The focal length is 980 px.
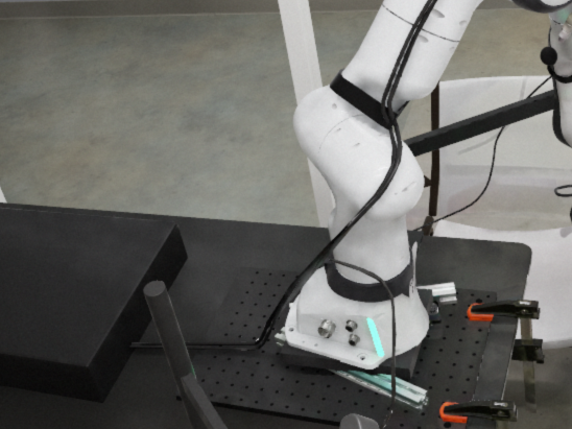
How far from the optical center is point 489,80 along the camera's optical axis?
7.233 feet

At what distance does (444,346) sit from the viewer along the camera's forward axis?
1.537 m

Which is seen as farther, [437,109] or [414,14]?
[437,109]

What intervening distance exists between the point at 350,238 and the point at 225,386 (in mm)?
356

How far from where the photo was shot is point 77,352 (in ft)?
5.098

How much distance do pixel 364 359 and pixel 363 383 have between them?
4.3 cm

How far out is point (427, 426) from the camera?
1.422 metres

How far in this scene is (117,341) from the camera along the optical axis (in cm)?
160.5

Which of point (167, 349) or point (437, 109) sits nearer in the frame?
point (167, 349)

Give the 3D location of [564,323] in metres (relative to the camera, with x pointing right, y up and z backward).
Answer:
(0.576, -0.225, -2.067)

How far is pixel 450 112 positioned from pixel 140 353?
978mm

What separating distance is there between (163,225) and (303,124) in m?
0.514

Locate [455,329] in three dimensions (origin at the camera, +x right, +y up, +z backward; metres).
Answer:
(0.267, -0.181, -1.561)

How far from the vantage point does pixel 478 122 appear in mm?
1653

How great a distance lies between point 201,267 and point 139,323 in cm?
18.5

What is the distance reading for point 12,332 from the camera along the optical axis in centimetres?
161.8

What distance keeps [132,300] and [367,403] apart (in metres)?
0.439

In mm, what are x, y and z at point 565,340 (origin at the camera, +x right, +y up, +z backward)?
(571, -259, -2041)

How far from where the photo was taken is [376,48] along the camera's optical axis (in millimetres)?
1239

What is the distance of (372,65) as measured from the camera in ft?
4.080
